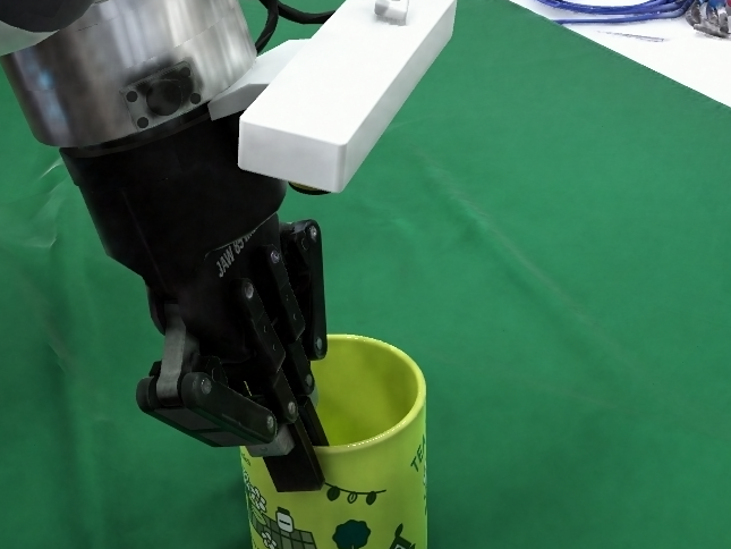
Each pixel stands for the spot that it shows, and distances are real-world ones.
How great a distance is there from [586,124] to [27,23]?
0.73m

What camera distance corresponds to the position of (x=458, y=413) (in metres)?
0.75

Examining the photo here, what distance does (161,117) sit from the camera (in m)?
0.46

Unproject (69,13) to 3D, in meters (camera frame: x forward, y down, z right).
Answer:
(0.388, -0.074, -0.083)

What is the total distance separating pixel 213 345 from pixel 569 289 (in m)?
0.39

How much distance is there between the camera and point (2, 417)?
0.76 m

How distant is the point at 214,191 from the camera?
492 millimetres

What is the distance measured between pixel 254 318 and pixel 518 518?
0.22m

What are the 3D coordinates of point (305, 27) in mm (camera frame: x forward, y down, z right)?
(1230, -221, -54)

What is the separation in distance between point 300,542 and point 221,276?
0.486 ft

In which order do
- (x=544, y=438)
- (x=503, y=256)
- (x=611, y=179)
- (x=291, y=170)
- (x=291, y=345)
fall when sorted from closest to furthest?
(x=291, y=170)
(x=291, y=345)
(x=544, y=438)
(x=503, y=256)
(x=611, y=179)

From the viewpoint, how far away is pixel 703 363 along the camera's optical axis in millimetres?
788

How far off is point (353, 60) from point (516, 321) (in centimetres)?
38.5

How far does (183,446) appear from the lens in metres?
0.74

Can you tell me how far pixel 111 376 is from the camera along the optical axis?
0.80 metres

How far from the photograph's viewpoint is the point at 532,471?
0.71 metres

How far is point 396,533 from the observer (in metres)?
0.61

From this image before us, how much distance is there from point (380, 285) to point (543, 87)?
0.32m

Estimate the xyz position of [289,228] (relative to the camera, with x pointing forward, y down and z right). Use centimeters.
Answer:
(58.8, -2.0, -3.2)

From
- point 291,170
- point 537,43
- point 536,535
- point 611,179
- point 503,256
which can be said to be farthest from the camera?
point 537,43

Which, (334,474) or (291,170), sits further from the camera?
(334,474)

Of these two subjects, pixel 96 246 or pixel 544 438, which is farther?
pixel 96 246
